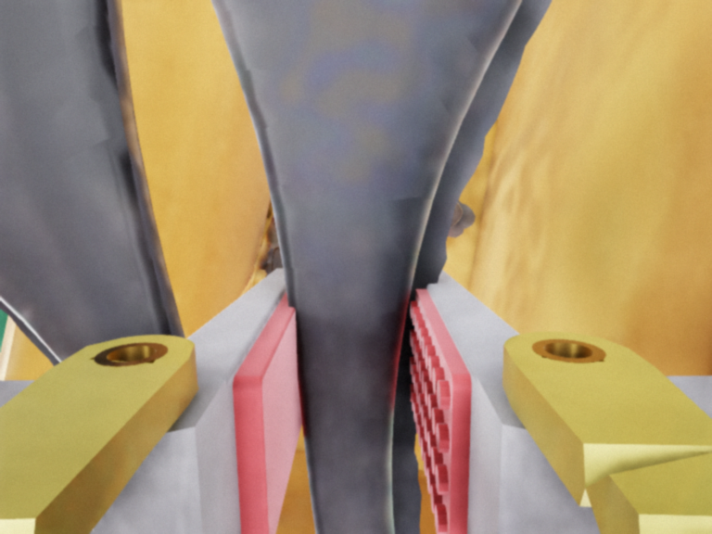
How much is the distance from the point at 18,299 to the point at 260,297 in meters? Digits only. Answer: 0.040
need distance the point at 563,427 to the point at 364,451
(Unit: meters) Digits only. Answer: 0.057
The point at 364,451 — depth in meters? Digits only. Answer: 0.086
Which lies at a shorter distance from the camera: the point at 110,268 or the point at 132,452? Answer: point at 132,452
